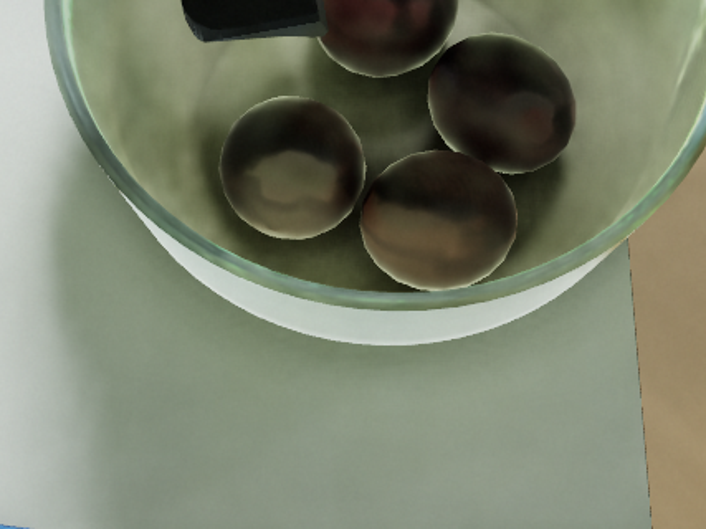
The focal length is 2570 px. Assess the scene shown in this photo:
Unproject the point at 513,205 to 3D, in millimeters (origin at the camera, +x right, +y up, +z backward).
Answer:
(29, 11, -460)

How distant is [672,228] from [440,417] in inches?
35.85

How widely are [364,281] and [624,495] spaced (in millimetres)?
61

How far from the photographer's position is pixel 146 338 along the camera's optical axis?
1.544ft

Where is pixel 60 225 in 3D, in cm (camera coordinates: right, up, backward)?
(-5.5, 0.7, -47.9)

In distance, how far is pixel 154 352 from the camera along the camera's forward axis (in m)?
0.469

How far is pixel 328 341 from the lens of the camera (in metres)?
0.471

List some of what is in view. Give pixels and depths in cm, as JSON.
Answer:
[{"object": "grape", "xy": [265, 151], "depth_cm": 45.4}]

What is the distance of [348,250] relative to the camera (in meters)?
0.475

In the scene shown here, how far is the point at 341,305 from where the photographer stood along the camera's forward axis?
41.0 cm

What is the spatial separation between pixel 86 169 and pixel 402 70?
6.2 centimetres

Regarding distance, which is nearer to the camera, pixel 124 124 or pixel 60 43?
pixel 60 43

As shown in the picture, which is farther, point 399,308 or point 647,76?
point 647,76

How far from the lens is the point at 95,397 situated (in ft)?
1.528

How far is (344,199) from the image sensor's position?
1.509ft

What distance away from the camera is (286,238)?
18.71 inches

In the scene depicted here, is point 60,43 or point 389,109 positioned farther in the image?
point 389,109

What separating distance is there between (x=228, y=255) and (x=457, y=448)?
0.240 ft
